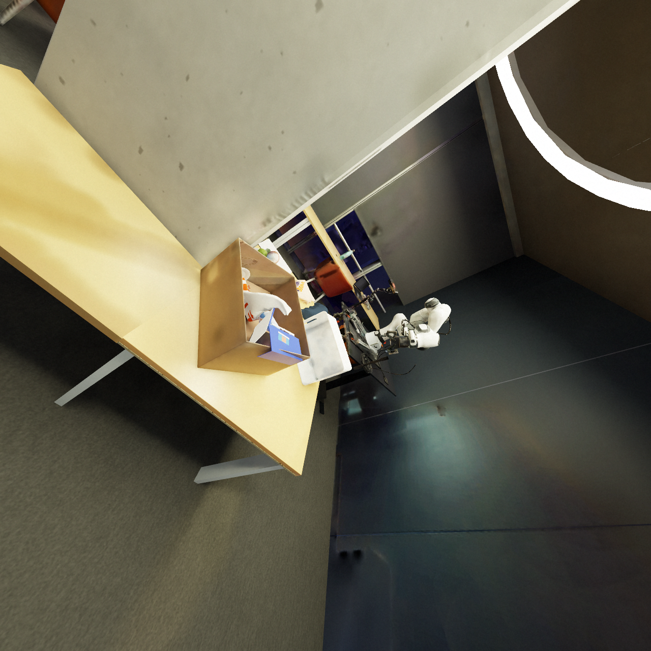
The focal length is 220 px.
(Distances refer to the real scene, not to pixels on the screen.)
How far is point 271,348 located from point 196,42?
926mm

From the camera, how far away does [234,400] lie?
89.2 cm

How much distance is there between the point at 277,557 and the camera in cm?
153.3

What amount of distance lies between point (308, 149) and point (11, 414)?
151.9cm

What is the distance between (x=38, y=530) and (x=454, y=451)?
249.6 centimetres

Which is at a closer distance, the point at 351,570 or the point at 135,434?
the point at 135,434

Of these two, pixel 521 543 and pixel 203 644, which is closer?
pixel 203 644

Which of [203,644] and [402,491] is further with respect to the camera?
[402,491]

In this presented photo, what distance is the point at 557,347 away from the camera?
2084 millimetres

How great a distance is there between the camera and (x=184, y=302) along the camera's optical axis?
880mm

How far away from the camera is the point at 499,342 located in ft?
8.023

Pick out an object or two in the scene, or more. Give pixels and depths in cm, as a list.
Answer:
- white box [328,357]: 143.7 cm
- blue carton [283,339]: 88.6 cm

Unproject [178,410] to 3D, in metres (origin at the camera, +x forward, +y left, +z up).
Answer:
(1.378, 0.915, -0.531)

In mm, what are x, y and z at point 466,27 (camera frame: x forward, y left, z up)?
(560, -357, 756)

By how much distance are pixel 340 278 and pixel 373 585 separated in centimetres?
305.6

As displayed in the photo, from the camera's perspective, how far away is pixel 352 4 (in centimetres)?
56.3

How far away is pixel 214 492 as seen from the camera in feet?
4.477

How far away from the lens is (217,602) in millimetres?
1171
